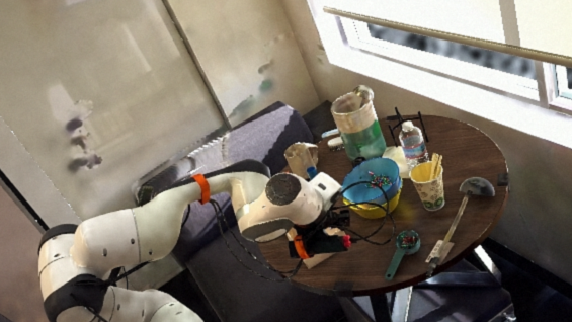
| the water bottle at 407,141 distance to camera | 153 centimetres. |
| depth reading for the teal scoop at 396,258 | 140 centimetres. |
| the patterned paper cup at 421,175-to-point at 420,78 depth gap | 98 centimetres. |
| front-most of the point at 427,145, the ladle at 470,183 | The ladle at 470,183. |
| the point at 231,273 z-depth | 263 centimetres. |
